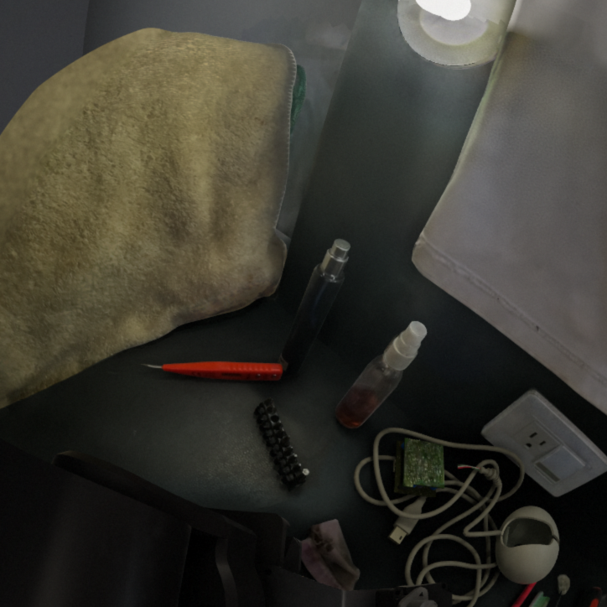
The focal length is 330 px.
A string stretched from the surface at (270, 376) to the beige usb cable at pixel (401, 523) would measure 18.4cm.
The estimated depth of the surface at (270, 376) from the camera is 30.9cm.
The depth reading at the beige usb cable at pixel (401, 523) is 22.7cm.
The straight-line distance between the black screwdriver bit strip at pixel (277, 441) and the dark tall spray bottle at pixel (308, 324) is 10.5cm.
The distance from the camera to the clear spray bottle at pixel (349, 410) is 28.2cm.
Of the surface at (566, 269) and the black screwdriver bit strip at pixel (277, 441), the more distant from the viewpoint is the black screwdriver bit strip at pixel (277, 441).
